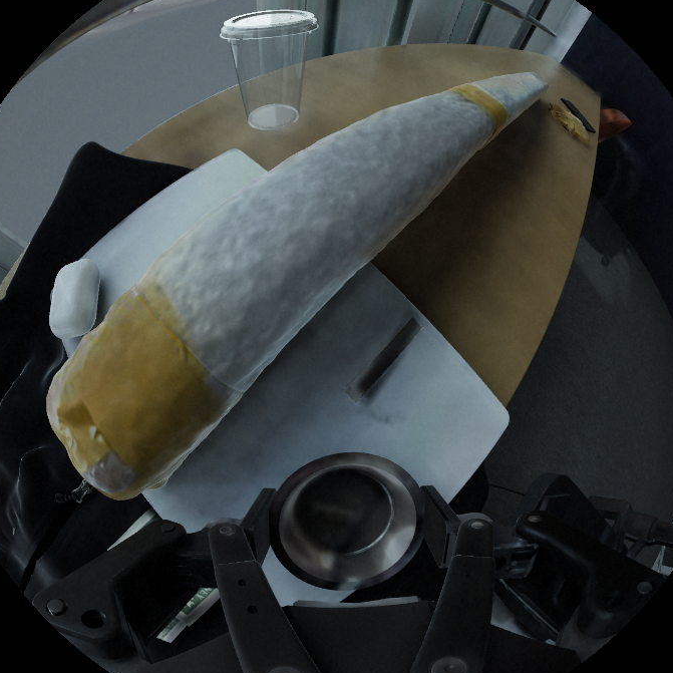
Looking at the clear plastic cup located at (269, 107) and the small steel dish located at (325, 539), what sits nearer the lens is the small steel dish.
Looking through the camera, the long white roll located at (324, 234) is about 10 cm away.
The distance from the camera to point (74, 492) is 12 cm.
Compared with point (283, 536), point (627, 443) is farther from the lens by 81 cm.
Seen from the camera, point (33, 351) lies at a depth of 14 cm.
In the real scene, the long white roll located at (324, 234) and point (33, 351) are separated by 25 cm, point to point.
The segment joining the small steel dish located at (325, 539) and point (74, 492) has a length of 19 cm.
